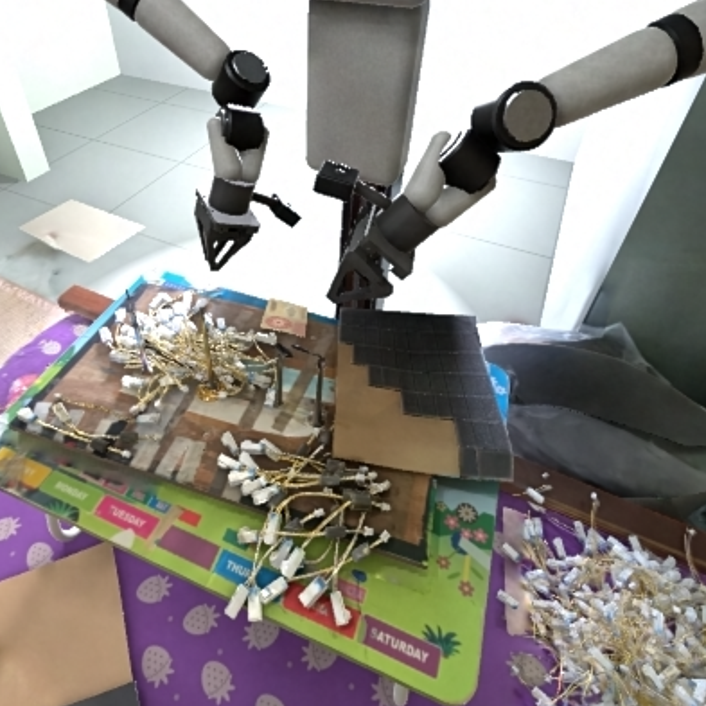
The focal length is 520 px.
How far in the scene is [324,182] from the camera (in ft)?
1.70

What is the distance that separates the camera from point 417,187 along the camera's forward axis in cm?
51.6

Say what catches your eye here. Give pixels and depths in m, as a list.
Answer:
- brown rectangular board [309, 396]: 0.645 m

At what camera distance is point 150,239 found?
2.01m

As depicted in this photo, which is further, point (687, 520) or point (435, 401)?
point (687, 520)

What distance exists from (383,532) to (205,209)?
45.1 centimetres

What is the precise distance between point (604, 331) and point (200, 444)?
32.90 inches

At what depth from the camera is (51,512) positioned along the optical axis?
0.54m

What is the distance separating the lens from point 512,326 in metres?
1.10

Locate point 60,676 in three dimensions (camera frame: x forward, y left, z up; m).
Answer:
(0.668, 0.372, -0.388)

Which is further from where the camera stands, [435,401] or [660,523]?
[660,523]

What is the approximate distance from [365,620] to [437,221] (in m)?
0.38

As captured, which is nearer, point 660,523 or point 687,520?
point 660,523

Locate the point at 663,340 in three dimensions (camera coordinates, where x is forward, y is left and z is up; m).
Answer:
(1.047, -0.562, 0.047)

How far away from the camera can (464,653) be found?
0.51 m

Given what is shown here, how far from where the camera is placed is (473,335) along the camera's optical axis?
2.385 ft

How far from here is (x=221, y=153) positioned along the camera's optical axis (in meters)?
0.61

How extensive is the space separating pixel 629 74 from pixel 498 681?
713 millimetres
